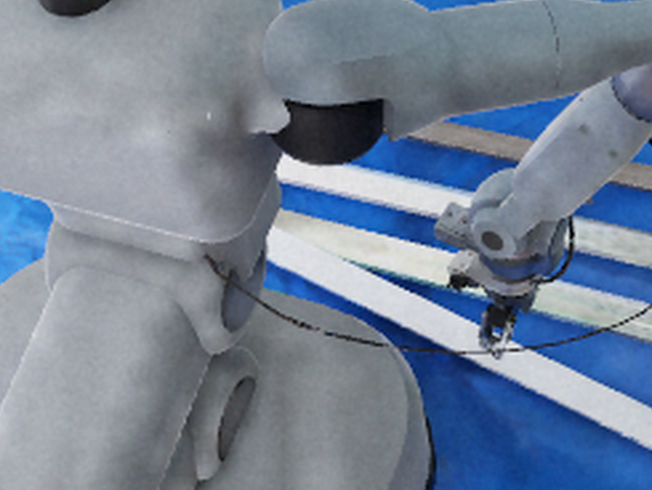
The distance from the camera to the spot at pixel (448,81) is 1.10 m.
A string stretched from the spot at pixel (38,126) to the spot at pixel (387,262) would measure 0.81 m.
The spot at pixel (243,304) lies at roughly 1.40 m from the camera.
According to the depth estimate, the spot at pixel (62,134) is 1.14 m from the camera.
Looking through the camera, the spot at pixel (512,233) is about 1.42 m away.
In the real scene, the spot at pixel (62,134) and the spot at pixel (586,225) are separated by 0.93 m, point to point.
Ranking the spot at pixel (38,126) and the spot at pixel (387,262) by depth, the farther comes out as the spot at pixel (387,262).
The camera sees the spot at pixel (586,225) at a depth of 1.85 m.
